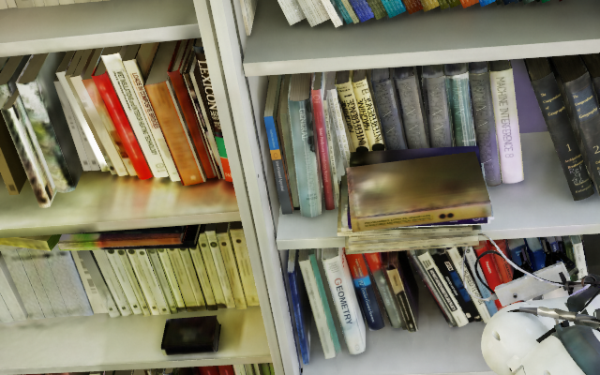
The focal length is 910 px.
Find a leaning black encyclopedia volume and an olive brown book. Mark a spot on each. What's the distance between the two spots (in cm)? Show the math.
Leaning black encyclopedia volume: pixel (548, 108), depth ≈ 157.9 cm
Olive brown book: pixel (390, 189), depth ≈ 157.7 cm
Difference in the image plane ≈ 31.1 cm
Depth difference = 157.9 - 157.7 = 0.2 cm
Distance = sqrt(difference in the image plane^2 + depth difference^2) = sqrt(31.1^2 + 0.2^2) = 31.1 cm
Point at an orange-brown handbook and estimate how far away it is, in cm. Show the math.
Position in the image: (155, 81)
Edges: (157, 48), (186, 185)
Apparent size = sqrt((186 - 157)^2 + (185 - 48)^2) = 140 px
Real size ≈ 26.9 cm
Depth = focal length * real size / apparent size = 910 * 26.9 / 140 = 174.8 cm
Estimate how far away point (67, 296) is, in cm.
206.9
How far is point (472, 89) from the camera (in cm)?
164.4
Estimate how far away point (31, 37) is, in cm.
148.4
